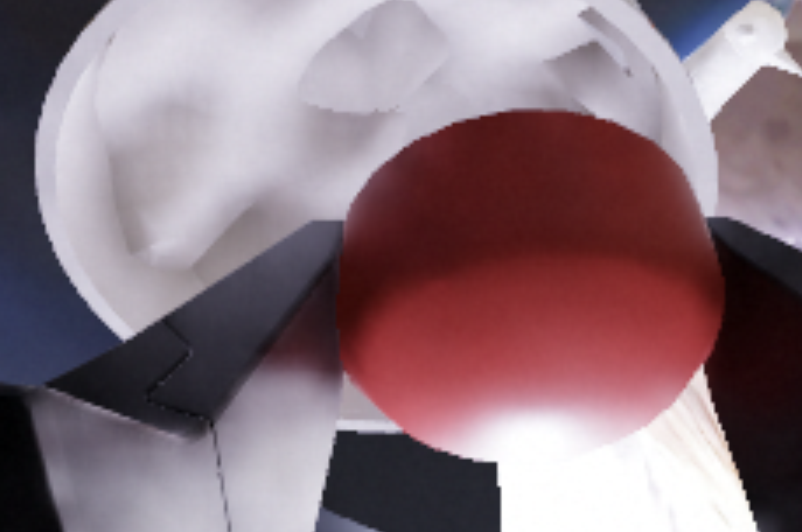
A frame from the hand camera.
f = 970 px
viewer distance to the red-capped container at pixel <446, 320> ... 9.0 centimeters.
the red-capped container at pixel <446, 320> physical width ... 3.9 centimeters.
